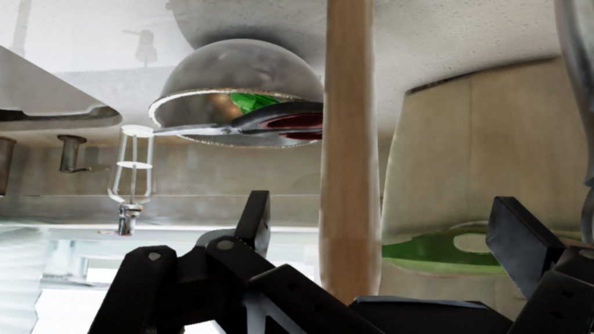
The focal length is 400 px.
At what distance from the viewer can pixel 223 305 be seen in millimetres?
115

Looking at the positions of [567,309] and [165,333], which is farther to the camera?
[165,333]

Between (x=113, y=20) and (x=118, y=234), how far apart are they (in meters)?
0.414

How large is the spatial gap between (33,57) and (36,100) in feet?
1.036

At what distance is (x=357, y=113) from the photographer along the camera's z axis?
253 mm

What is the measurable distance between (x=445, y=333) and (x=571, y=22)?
254 mm

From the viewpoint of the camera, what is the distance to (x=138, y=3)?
0.353 m

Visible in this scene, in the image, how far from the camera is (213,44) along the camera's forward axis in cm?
38.2

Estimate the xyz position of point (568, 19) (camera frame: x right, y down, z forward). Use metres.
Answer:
(0.173, -0.094, 0.259)

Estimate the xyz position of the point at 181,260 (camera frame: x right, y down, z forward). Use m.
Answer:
(-0.033, 0.027, 0.117)

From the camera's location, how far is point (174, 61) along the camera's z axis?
460 millimetres

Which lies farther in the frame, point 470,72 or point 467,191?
point 470,72

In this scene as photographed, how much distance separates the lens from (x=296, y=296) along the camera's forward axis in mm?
89

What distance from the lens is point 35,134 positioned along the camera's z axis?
0.783m

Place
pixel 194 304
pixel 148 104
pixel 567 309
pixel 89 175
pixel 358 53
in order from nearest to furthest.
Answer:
pixel 567 309
pixel 194 304
pixel 358 53
pixel 148 104
pixel 89 175

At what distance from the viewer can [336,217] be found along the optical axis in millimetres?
241

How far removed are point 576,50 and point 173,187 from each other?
713 mm
